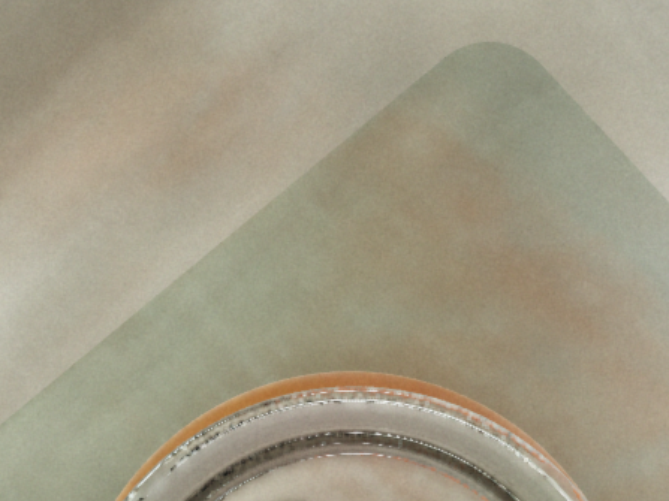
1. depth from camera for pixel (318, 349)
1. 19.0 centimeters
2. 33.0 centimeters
1.
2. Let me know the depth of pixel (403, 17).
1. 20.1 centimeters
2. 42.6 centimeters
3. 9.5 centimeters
1.
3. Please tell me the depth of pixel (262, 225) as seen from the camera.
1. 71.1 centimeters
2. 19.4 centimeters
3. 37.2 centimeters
2.
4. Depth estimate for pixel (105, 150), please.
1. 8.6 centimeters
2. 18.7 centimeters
2.
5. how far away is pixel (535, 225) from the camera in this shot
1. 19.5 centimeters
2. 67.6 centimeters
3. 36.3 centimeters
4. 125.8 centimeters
1.
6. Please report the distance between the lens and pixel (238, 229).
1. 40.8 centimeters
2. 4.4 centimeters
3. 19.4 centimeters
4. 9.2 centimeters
3.
